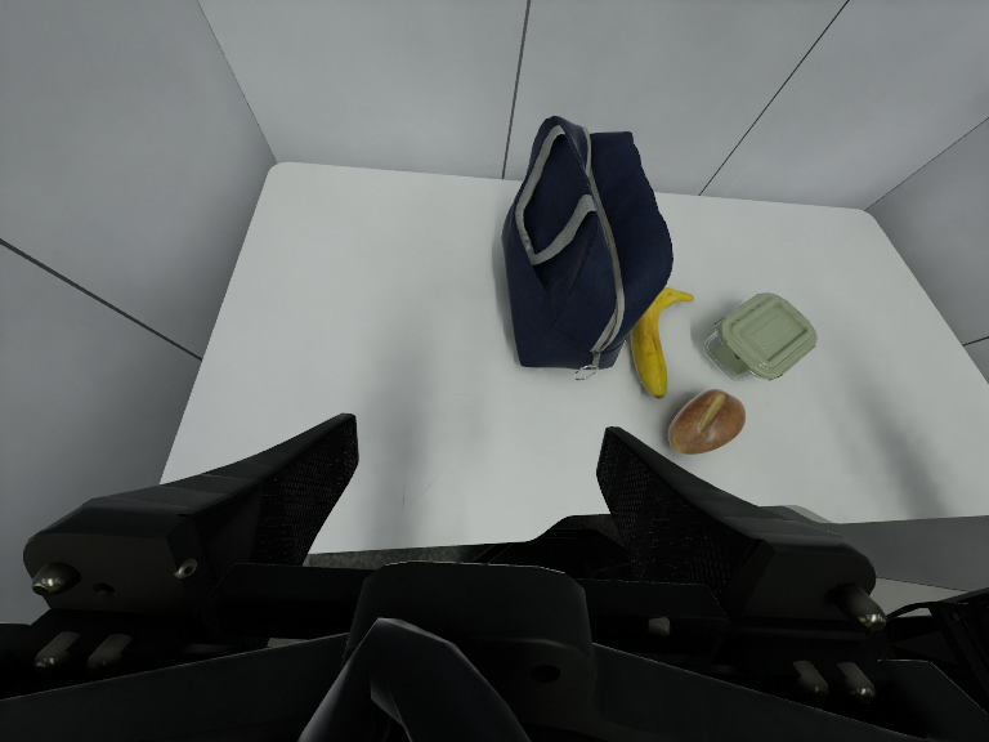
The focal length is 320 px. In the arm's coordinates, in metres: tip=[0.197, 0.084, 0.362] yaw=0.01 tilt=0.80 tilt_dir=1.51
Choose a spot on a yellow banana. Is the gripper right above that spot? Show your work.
Yellow banana: at (647, 374)
Going straight down, the gripper lands at: (463, 486)
Error right in the picture ≈ 0.236 m
Error up in the picture ≈ 0.154 m
Picture right, in the arm's axes = (cos(yaw), sin(yaw)) = (cos(0.01), sin(0.01)) = (1.000, 0.010)
Picture up, in the arm's axes = (-sin(yaw), cos(yaw)) = (-0.010, 1.000)
Move = error right × picture right + error up × picture up = 0.236 × (1.000, 0.010) + 0.154 × (-0.010, 1.000) = (0.234, 0.156) m
New position = tip + move = (0.197, 0.084) + (0.234, 0.156) = (0.431, 0.240) m
Length of the move = √(0.234² + 0.156²) = 0.281 m
Lined up (within 0.02 m)? 0.281 ≥ 0.02, so no
